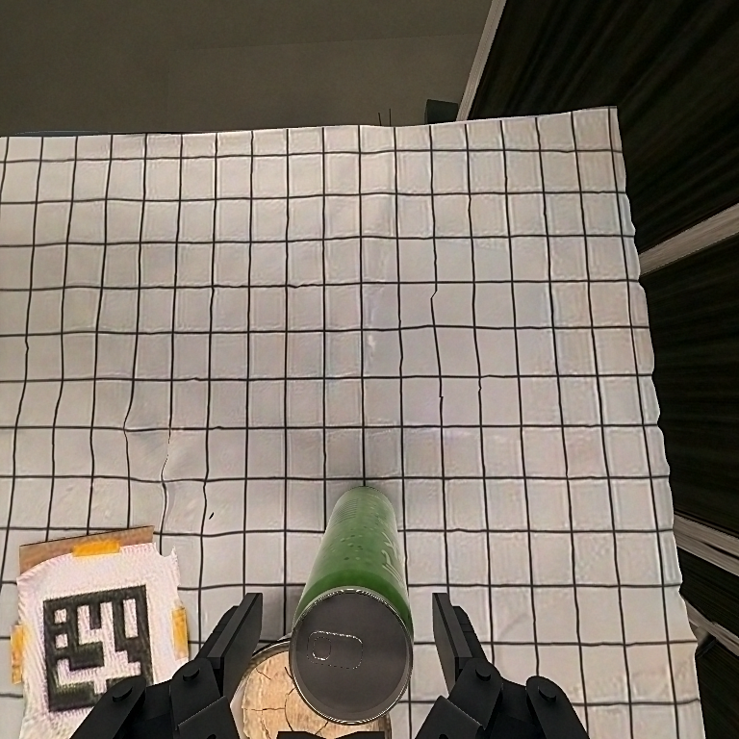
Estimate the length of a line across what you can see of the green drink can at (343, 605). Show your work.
Actual size ~ 5.1 cm
Opposite edges: (298, 605), (409, 605)
Size in the image = 409 - 298 = 111 px
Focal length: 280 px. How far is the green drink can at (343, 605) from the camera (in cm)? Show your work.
Depth = focal length * actual size / size in the image = 280 * 5.1 / 111 = 12.9 cm
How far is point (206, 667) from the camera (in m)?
0.098
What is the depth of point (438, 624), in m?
0.127
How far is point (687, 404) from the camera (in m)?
0.451
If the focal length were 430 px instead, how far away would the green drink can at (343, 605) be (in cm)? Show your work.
Depth = focal length * actual size / size in the image = 430 * 5.1 / 111 = 19.8 cm
